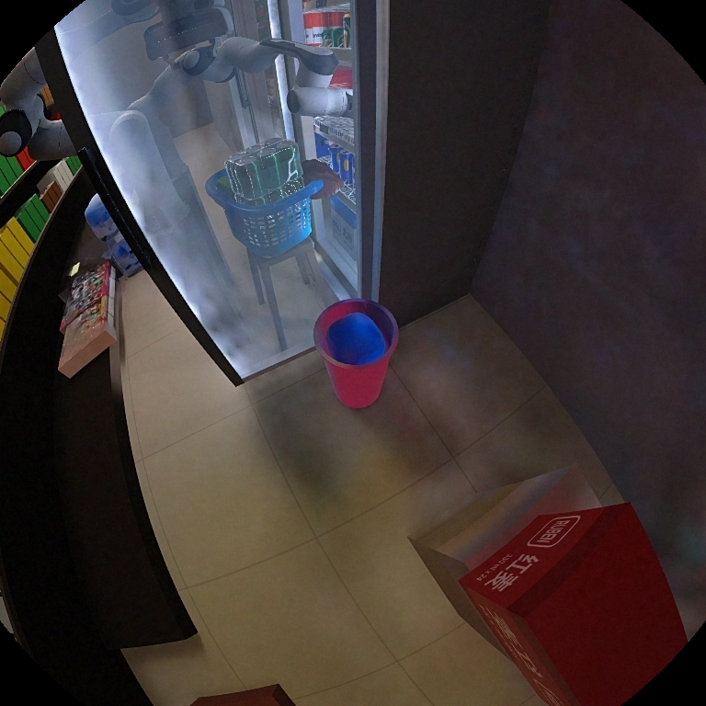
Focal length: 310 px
**Please compute the straight-line distance between pixel x=460, y=224 and pixel x=410, y=302. In cm, please.**
approx. 39.8 cm

**Need depth of pixel x=390, y=299 from the camera. In cm, please.**
approx. 116.7 cm

**Estimate the camera's range to pixel x=485, y=232. In cm, please.**
approx. 112.0 cm

**distance pixel x=388, y=246 and pixel x=400, y=103
In cm, please.**
approx. 45.7 cm

